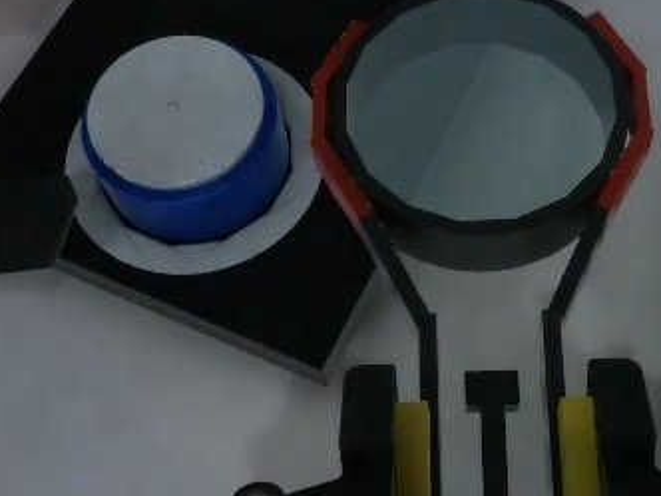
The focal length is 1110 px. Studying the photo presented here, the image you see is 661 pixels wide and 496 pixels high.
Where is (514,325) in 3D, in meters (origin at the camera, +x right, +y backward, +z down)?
(0.043, -0.254, 0.018)

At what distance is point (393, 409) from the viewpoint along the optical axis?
164 millimetres

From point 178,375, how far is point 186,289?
0.067 feet

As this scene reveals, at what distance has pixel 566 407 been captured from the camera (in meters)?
0.163

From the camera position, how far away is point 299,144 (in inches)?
10.53

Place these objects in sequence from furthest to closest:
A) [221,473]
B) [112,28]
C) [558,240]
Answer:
[112,28]
[221,473]
[558,240]

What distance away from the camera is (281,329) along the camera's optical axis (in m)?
0.247

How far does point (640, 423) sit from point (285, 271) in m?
0.114

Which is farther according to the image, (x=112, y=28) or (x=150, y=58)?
(x=112, y=28)

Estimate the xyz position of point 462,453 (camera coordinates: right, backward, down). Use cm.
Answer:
(2.9, -24.2, 4.5)

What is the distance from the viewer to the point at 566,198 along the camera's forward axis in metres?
0.188

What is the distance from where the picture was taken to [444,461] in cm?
24.2

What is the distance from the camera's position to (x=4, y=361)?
0.869ft

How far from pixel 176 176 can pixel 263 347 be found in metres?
0.042

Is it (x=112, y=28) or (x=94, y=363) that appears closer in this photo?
(x=94, y=363)

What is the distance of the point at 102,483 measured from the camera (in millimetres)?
249

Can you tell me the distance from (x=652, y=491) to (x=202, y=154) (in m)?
0.132

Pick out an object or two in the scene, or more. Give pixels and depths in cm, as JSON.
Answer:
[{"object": "round glass disc", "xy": [526, 160], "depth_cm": 19.3}, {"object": "short blue cylinder", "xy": [210, 136], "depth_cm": 24.7}]
